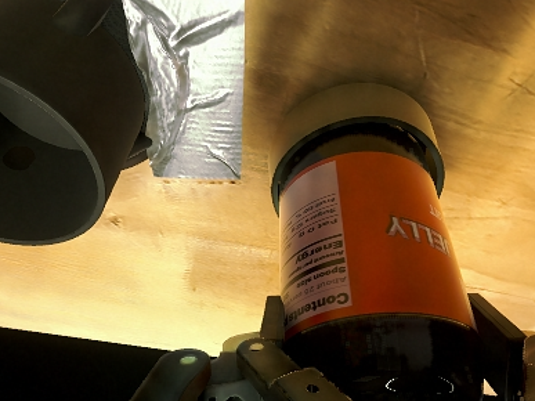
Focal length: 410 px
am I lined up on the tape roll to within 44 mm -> nope
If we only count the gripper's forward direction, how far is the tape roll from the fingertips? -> about 21 mm
